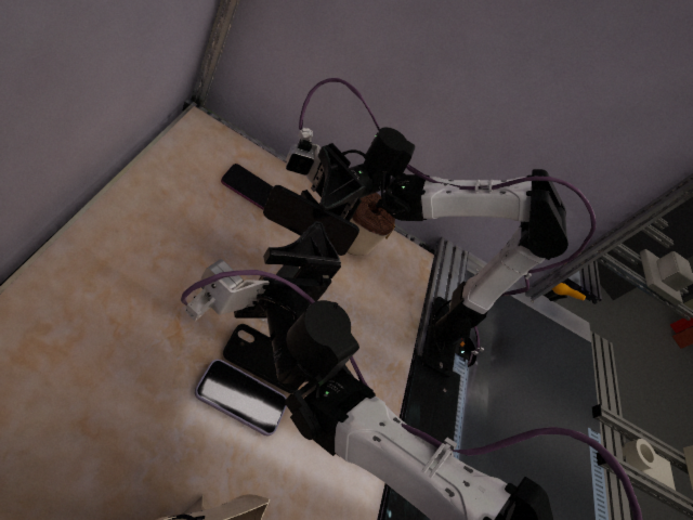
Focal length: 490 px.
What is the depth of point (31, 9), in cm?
52.0
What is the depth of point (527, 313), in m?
1.329
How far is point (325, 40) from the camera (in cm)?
105.7
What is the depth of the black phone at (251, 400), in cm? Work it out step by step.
Actual span ≈ 14.5 cm
Opposite edges: (205, 376), (280, 416)
Span in the image = √((280 - 205)² + (416 - 376)²) = 85 px
Depth = focal length · actual span / span in the image = 490 · 14.5 / 85 = 83.6 cm
